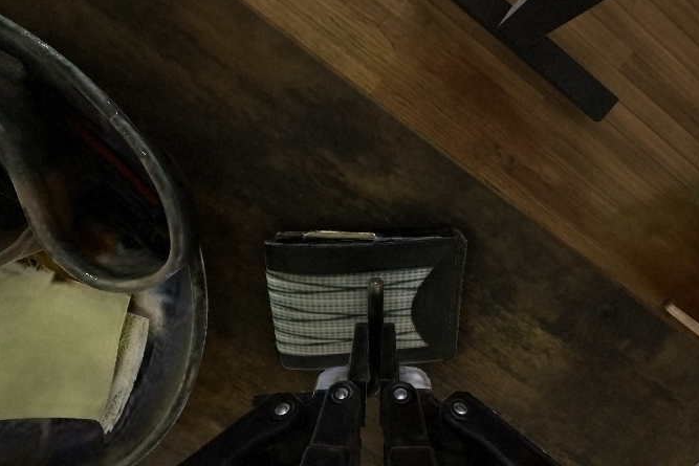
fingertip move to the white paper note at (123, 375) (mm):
left: 161, then down: 52, then forward: 34
